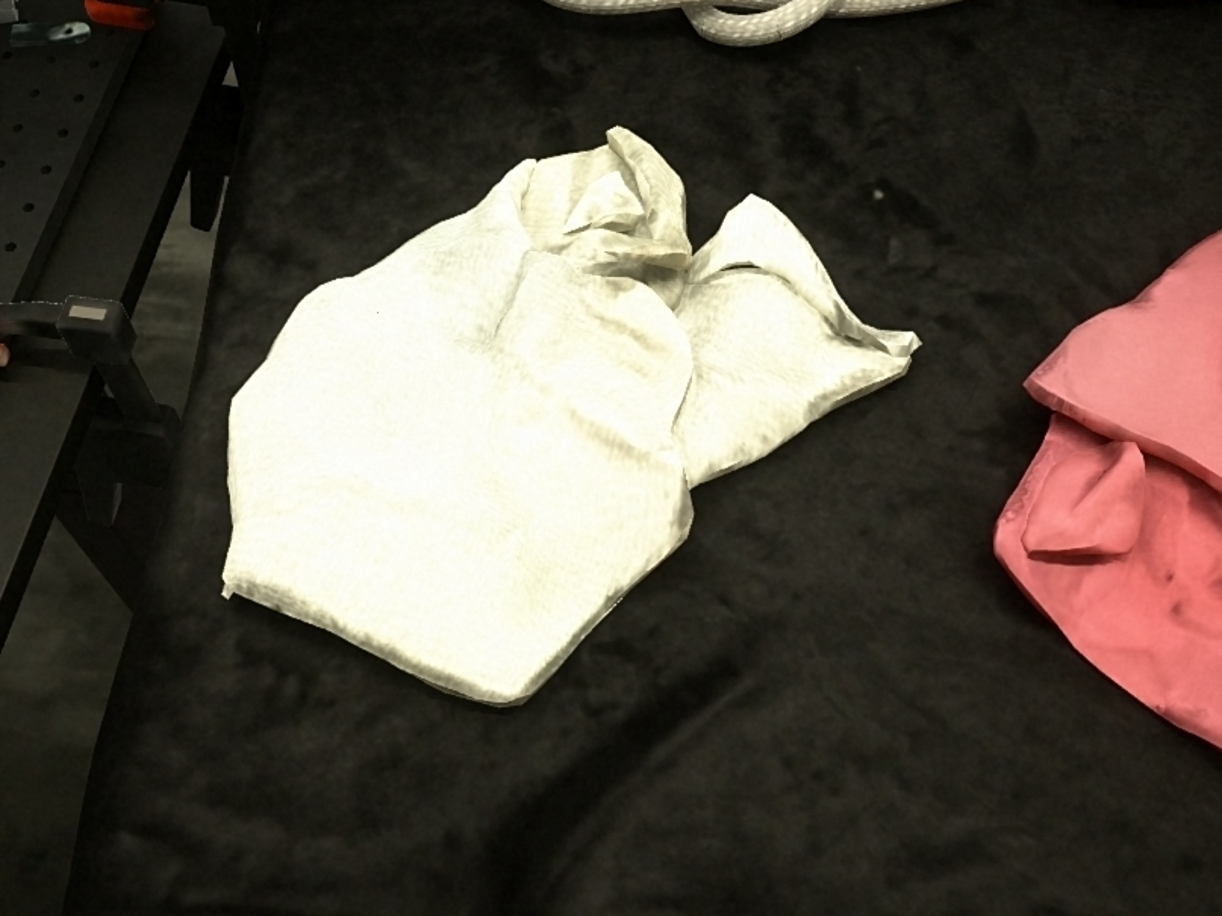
- Length of the white cloth at <512, 506> (longest side) (centimeters)? No need to be exact. Leave out the unit.
= 22
- What's the distance from my viewpoint to the white cloth at <512, 506> (centimeters)? No need to be exact. Leave out the unit.
= 38
